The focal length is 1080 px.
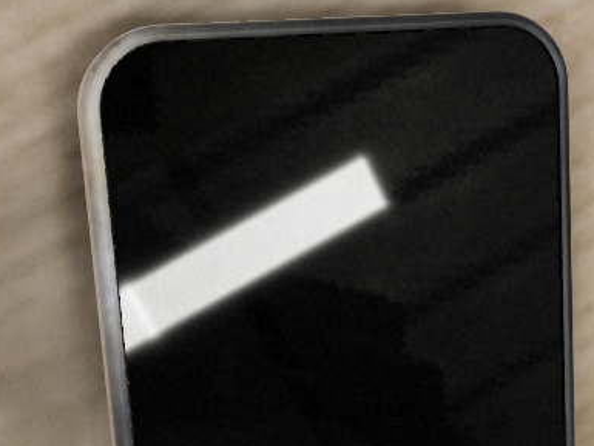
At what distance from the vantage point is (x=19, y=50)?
0.171 metres

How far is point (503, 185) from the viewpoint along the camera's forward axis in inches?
6.96

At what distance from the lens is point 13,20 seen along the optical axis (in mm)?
171

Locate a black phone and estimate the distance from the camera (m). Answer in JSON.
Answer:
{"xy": [429, 323], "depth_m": 0.176}

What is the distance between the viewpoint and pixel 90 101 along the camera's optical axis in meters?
0.158

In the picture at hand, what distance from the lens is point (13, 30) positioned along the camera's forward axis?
0.561 ft

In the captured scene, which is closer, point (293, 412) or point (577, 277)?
point (293, 412)

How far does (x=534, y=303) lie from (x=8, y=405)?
0.088m

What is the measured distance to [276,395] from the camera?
0.171 meters

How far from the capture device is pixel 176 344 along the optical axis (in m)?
0.166

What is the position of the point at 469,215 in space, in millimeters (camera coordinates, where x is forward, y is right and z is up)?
(176, 28, 1)

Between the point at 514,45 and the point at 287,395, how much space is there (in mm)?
67

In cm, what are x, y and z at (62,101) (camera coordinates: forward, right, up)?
(17.3, -3.7, 1.9)

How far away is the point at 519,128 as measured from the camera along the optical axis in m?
0.176

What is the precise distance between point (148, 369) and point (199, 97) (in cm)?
4.2

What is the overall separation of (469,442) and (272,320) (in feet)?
0.135
